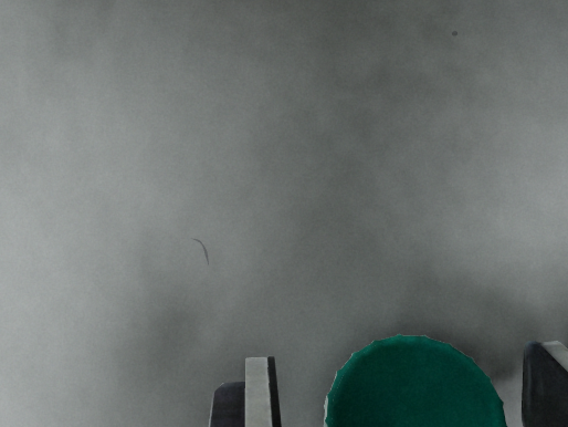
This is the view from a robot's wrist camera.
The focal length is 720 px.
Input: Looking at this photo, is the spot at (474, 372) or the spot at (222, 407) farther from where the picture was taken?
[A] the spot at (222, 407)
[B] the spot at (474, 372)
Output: [B]
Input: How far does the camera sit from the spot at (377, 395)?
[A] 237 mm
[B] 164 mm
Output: [B]
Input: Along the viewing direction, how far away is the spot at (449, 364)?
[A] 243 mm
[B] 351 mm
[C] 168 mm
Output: [C]
